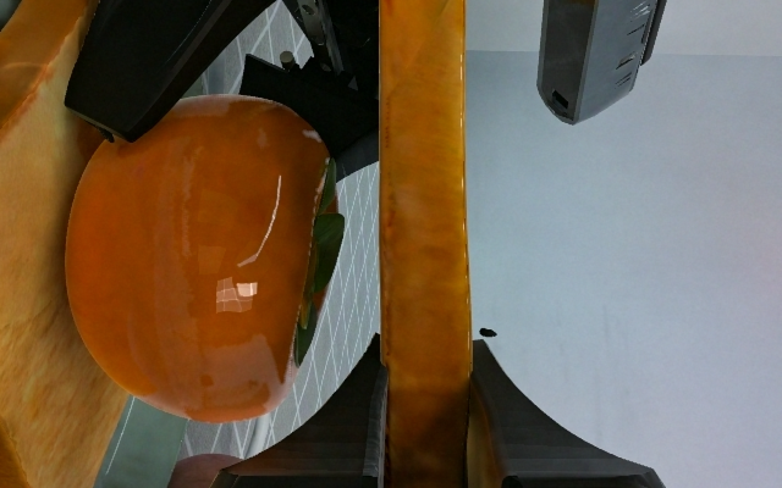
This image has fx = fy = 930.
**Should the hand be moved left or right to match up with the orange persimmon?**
Left.

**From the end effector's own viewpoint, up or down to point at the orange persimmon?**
Up.

